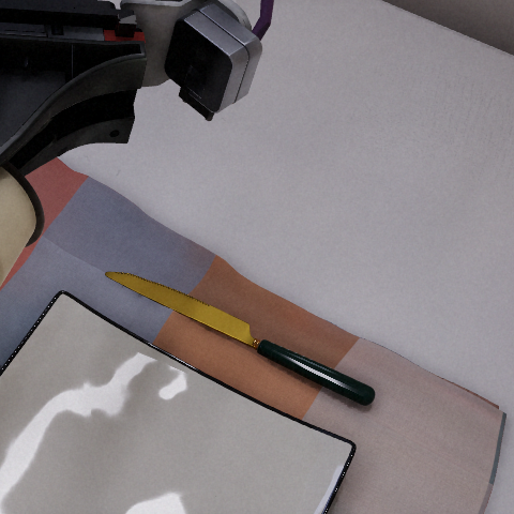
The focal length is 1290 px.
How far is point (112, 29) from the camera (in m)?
0.646
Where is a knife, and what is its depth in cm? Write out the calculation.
Location: (233, 323)
Opposite edges: (121, 271), (373, 399)
Apparent size = √((373 − 121)² + (399 − 271)²) = 283 px
True size ≈ 18.9 cm
Distance from the camera = focal length × true size ÷ apparent size = 1290 × 18.9 ÷ 283 = 86.2 cm
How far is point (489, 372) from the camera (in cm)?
88.1
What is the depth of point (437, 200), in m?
0.969
